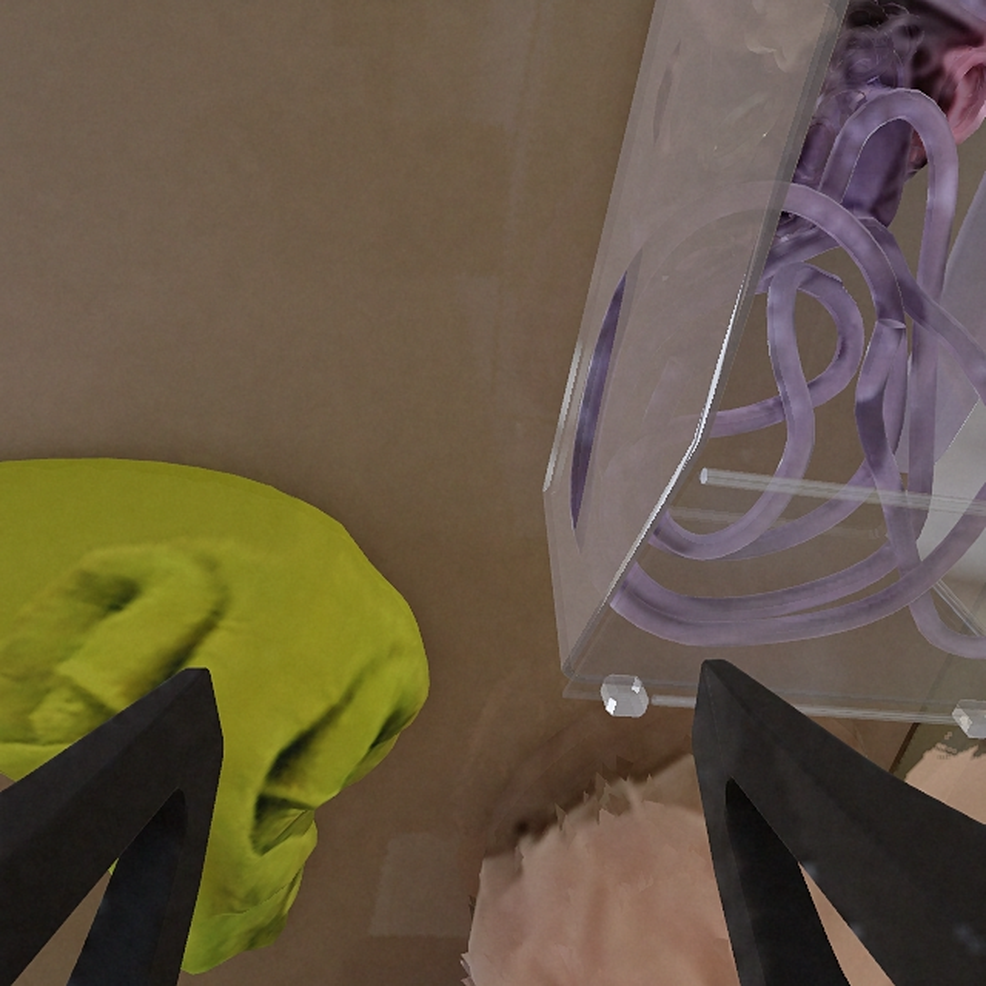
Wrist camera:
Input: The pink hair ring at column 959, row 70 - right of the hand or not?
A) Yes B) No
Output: A)
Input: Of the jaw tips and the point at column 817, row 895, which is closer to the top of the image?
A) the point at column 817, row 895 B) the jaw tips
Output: B)
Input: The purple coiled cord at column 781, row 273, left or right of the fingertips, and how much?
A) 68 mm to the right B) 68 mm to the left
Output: A)
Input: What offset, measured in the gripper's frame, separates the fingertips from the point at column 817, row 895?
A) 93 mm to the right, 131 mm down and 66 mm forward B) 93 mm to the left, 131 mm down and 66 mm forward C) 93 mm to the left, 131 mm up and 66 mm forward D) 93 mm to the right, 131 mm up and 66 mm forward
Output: A)
